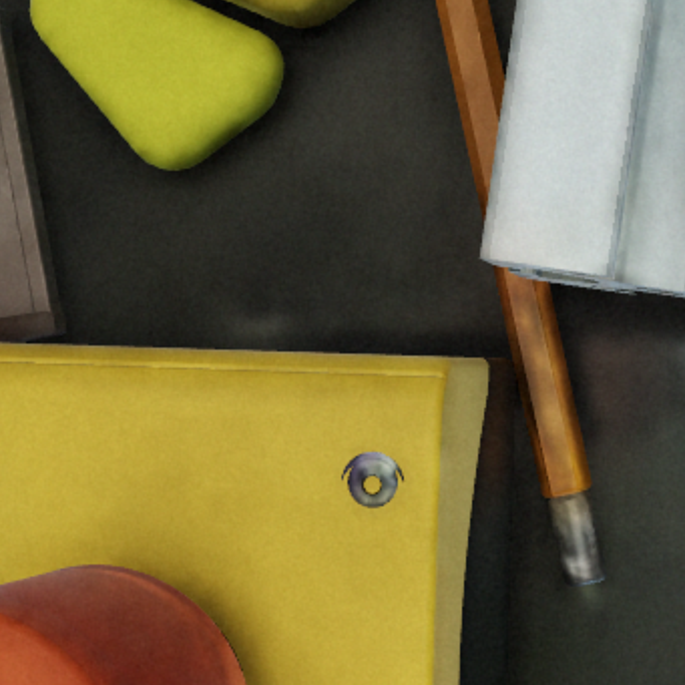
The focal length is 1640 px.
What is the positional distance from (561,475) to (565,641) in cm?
2.5

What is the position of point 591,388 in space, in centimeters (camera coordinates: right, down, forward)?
(3.6, 0.7, 23.5)

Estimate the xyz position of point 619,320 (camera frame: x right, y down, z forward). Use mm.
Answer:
(40, -3, 234)

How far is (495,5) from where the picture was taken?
0.239m

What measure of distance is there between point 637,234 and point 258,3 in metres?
0.070

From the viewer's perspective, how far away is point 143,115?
241 millimetres

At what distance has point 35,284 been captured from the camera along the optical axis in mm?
248

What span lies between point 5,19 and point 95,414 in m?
0.086

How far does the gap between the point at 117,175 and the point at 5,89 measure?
0.021 m

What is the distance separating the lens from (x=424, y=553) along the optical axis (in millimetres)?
182

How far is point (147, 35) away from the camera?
0.241 m

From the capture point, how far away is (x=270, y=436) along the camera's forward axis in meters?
0.188

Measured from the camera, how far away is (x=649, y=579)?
232mm

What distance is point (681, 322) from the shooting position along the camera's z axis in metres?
0.232
